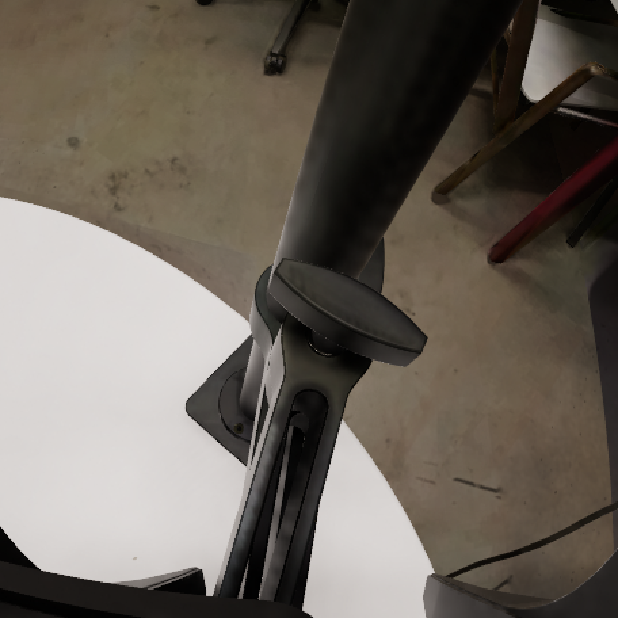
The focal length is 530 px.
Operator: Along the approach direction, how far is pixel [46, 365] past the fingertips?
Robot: approximately 202 mm
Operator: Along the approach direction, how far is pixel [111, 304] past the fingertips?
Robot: approximately 245 mm
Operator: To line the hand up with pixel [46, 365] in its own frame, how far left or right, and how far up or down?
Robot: 199 mm left, 32 mm down
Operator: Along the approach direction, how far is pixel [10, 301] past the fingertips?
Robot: approximately 228 mm
